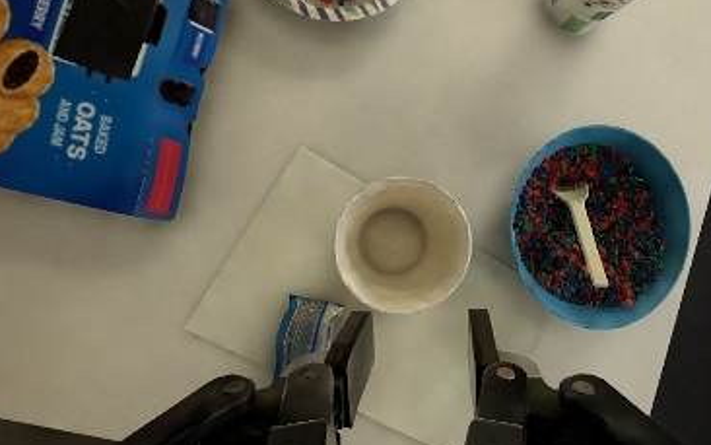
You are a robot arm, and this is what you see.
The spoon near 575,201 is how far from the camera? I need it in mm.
Around 294 millimetres.

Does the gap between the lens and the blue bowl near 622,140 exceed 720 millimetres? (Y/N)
N.

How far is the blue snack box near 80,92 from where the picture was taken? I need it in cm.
Around 32.6 centimetres.

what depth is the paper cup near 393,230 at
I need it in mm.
Around 347 millimetres.

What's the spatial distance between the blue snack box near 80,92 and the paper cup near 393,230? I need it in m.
Around 0.242 metres.

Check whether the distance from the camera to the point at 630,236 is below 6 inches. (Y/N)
N.

